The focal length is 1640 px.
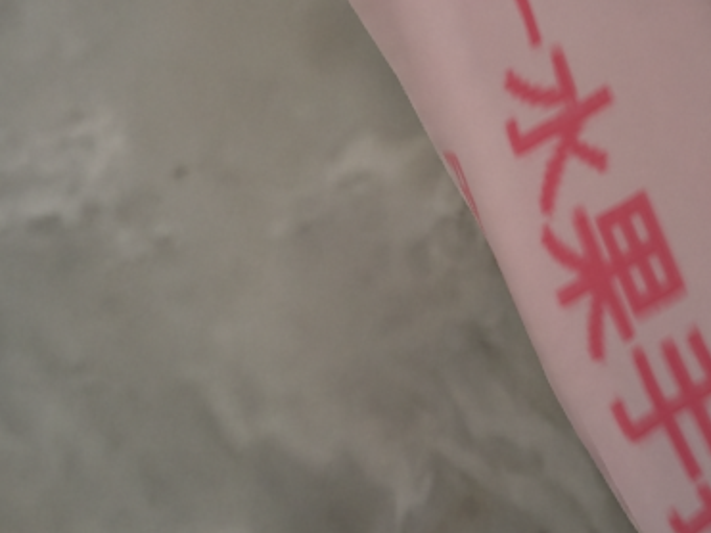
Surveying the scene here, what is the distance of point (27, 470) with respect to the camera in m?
0.192

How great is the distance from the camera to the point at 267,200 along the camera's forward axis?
0.200 meters

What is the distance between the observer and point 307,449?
0.201 m

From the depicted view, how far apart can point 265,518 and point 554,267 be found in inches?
2.64

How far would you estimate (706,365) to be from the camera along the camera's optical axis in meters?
0.149

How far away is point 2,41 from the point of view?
0.629 ft

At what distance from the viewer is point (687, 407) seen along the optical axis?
0.489ft

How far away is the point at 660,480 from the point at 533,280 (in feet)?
0.071

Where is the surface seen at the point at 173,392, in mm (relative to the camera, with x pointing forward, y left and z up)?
(197, 22, -15)

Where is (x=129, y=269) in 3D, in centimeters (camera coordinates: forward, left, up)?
(19.5, 2.7, 0.0)

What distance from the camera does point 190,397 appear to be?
0.197 meters

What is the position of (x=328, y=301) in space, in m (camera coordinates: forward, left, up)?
(0.202, 0.003, -0.004)

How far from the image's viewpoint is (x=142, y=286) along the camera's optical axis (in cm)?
19.6

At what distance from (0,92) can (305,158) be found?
0.037m

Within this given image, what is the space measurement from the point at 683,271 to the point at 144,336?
0.072 meters

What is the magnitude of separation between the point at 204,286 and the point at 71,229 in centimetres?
1.7

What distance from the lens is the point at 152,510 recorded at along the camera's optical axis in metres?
0.196
